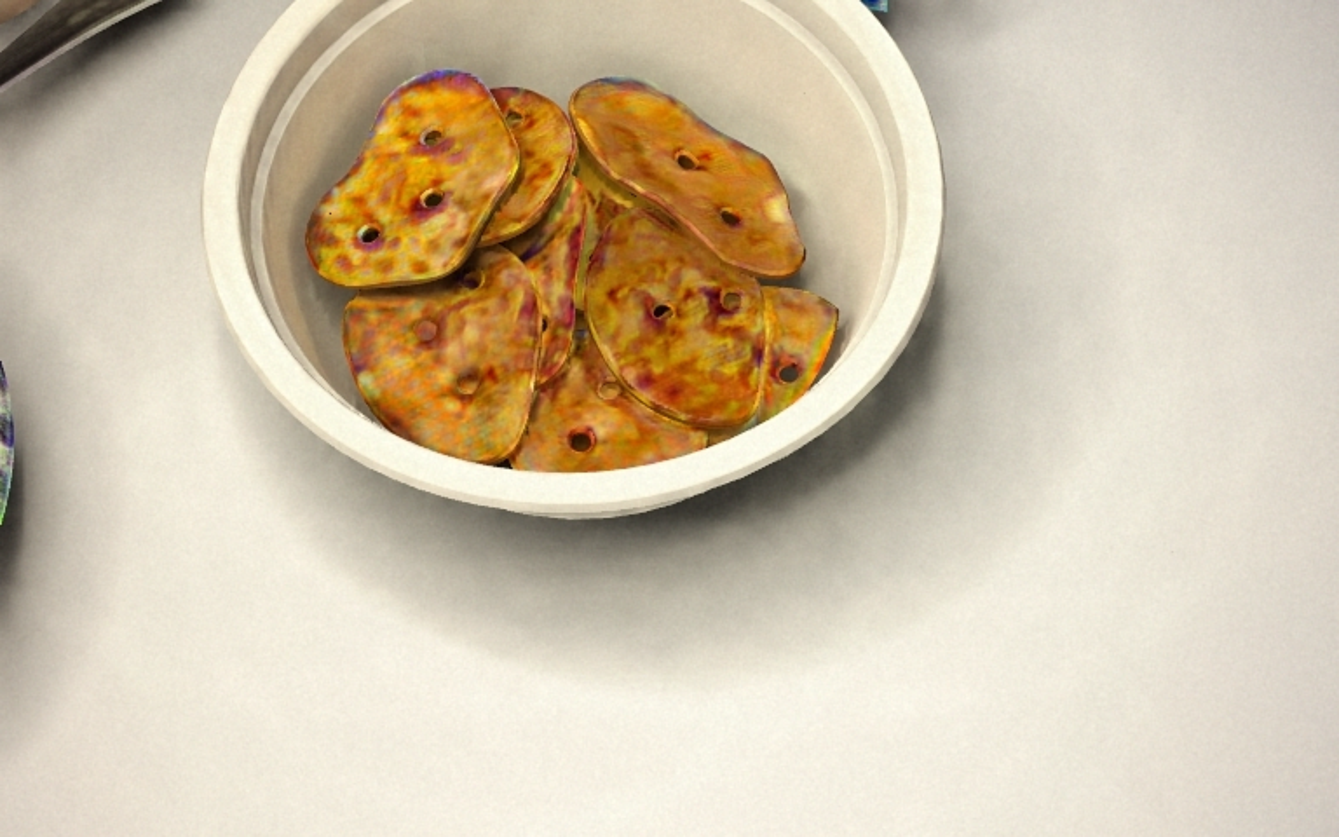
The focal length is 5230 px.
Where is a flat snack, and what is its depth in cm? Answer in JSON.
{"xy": [720, 358], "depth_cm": 110.2}
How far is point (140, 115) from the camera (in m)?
1.174
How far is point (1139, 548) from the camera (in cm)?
111.4
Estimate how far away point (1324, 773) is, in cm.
108.5
